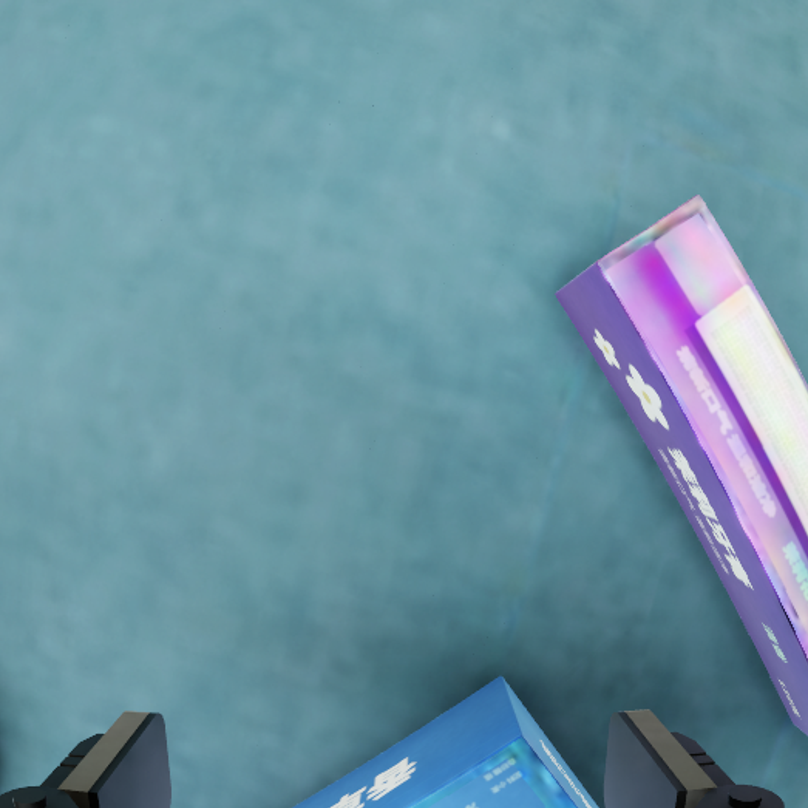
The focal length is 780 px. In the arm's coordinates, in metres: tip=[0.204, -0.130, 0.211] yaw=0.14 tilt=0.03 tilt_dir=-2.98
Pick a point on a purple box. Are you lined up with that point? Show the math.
Purple box: at (784, 478)
Going straight down, the gripper lands at: (396, 606)
Offset right in the image ≈ 0.111 m
Offset up in the image ≈ 0.049 m
Image right, in the arm's axes = (cos(yaw), sin(yaw)) = (cos(0.14), sin(0.14)) = (0.990, 0.140)
Image up, in the arm's axes = (-sin(yaw), cos(yaw)) = (-0.140, 0.990)
Move = offset right · image right + offset up · image up = 0.111 · (0.990, 0.140) + 0.049 · (-0.140, 0.990) = (0.103, 0.064) m
Target = tip + move = (0.204, -0.130) + (0.103, 0.064) = (0.307, -0.066) m
Length of the move = √(0.103² + 0.064²) = 0.121 m
Lined up (within 0.02 m)? 0.121 ≥ 0.02, so no
